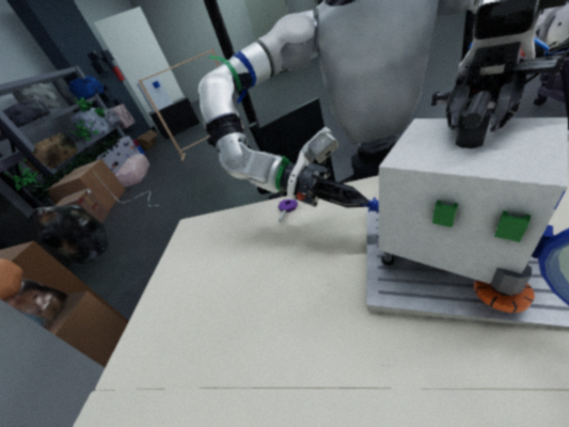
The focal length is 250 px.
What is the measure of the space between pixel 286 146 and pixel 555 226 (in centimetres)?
105.5

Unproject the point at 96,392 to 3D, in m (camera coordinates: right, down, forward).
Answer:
(-0.270, 0.256, 0.344)

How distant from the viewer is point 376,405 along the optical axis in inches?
10.26

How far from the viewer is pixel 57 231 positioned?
1454mm

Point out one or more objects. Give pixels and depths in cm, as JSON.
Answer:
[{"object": "light grey box", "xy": [509, 187], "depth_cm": 22.0}]

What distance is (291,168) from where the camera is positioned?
0.409 metres

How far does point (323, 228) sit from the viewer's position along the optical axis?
47.9 cm

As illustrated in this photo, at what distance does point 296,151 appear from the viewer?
1326mm

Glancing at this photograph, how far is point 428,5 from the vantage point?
17.91 inches

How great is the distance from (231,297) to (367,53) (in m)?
0.500

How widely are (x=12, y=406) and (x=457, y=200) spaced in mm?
807

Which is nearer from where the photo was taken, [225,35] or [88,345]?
[88,345]

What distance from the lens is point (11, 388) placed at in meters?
0.457

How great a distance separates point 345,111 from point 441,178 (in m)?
0.386

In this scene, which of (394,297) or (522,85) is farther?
(394,297)

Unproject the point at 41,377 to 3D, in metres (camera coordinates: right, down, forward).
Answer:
(-0.534, 0.358, 0.515)

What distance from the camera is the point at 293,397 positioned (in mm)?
282
